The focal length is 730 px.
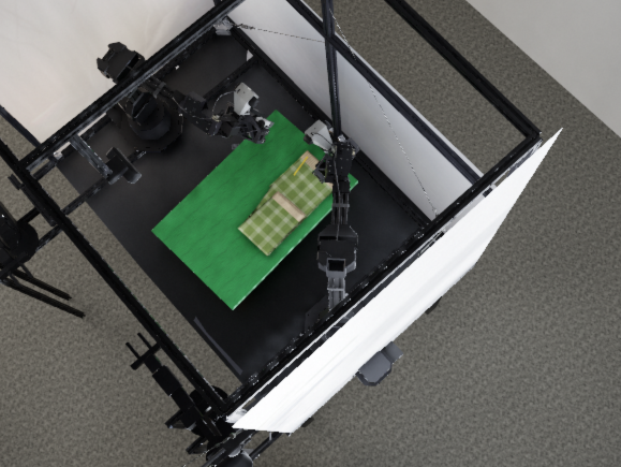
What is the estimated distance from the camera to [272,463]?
2857mm

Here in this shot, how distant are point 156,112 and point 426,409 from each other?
59.93 inches

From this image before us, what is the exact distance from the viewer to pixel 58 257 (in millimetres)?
3143

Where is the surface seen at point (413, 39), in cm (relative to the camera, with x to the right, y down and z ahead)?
(46.5, -87.7, 330.7)

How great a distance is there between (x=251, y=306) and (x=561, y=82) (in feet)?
5.896

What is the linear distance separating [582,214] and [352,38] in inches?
50.12

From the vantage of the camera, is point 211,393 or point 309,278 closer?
point 211,393

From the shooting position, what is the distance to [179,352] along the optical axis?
3.948ft

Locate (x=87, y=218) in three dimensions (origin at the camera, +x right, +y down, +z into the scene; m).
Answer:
(-0.963, -0.065, 3.181)

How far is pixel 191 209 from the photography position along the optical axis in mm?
2292

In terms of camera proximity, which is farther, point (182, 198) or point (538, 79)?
point (538, 79)

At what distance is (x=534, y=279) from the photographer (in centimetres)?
297.9

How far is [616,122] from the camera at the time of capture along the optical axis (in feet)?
10.061

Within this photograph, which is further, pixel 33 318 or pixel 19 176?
pixel 33 318

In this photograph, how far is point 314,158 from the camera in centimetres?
230.1

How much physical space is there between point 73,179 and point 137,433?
108.9 cm

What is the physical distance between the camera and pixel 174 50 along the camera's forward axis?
135.7 cm

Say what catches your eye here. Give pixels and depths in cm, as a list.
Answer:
- green plaid cloth (299,192): 227.4 cm
- board (210,217): 228.1 cm
